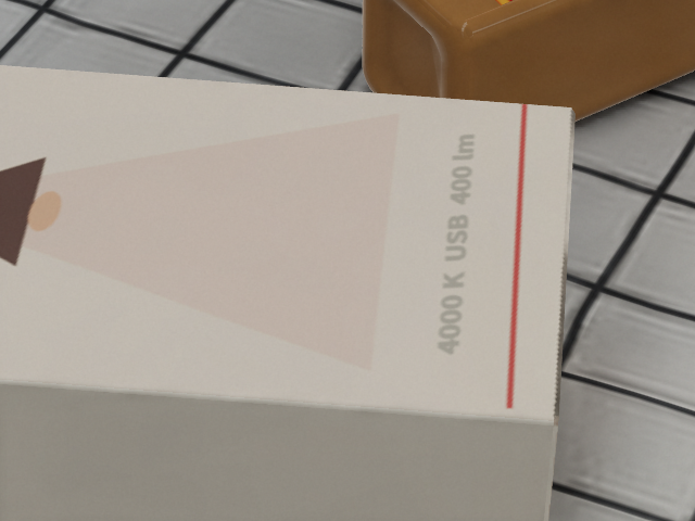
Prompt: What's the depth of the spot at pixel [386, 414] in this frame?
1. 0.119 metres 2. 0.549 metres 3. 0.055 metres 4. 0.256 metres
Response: 2. 0.549 metres

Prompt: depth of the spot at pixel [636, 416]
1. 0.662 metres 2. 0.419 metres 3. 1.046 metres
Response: 1. 0.662 metres

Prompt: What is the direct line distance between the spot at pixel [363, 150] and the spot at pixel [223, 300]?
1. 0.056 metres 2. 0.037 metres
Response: 1. 0.056 metres

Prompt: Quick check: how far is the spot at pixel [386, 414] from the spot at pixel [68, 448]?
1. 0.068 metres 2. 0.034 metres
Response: 1. 0.068 metres

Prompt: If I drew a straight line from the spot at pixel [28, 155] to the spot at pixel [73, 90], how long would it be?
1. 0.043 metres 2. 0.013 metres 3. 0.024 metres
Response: 3. 0.024 metres

